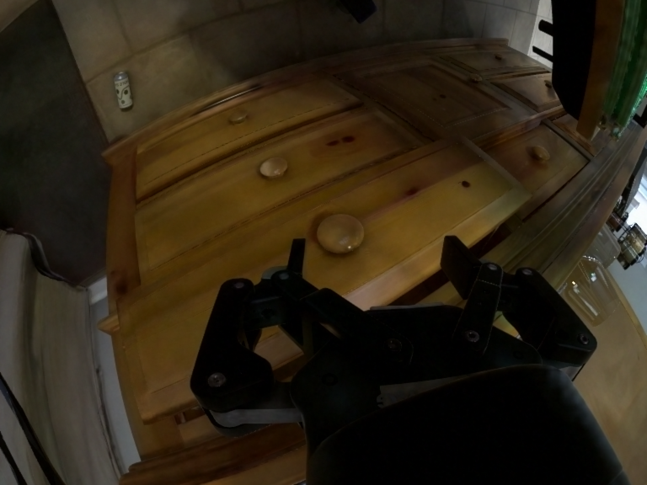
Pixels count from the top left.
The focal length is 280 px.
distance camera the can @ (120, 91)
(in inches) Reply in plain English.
Measured from the camera, the can @ (120, 91) is 20.4 in away.
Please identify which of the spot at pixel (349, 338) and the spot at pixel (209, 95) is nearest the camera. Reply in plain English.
Of the spot at pixel (349, 338) and the spot at pixel (209, 95), the shallower in depth is the spot at pixel (349, 338).
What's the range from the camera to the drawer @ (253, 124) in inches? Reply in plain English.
Looking through the camera, the drawer @ (253, 124) is about 21.9 in away.
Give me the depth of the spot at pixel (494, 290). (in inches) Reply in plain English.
From the lens, the spot at pixel (494, 290) is about 3.7 in away.
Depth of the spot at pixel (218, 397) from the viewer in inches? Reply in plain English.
The distance between the lens and the spot at pixel (218, 397) is 2.5 in.
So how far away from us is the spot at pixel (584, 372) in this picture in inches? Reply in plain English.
From the lens, the spot at pixel (584, 372) is about 19.5 in away.
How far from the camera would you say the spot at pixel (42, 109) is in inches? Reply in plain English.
The estimated depth of the spot at pixel (42, 109) from the camera is 16.4 in.
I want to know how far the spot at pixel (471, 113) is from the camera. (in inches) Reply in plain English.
The picture puts the spot at pixel (471, 113) at a depth of 22.0 in.
